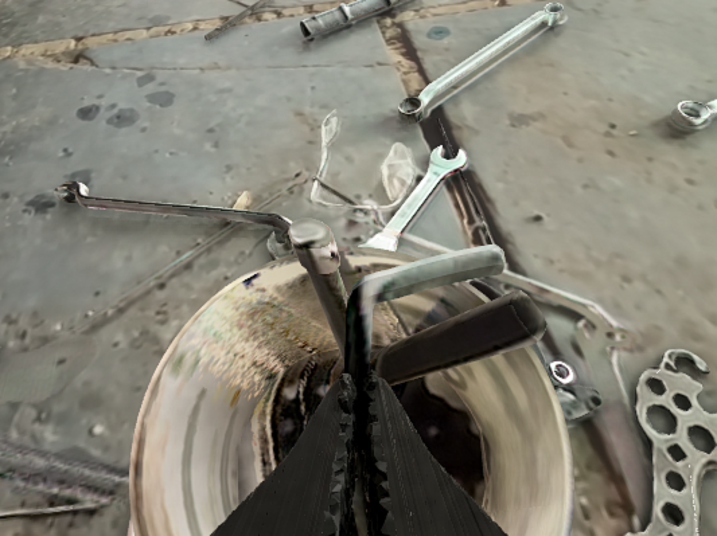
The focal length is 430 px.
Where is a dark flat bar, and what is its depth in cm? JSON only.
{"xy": [521, 329], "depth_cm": 12.2}
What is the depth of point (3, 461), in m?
0.263
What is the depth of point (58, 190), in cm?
35.5
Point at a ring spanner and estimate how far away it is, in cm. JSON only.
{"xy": [419, 102], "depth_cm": 39.7}
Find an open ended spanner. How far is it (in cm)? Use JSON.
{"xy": [401, 218], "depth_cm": 33.8}
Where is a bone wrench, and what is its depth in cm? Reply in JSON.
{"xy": [658, 442], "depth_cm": 24.9}
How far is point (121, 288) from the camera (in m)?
0.323
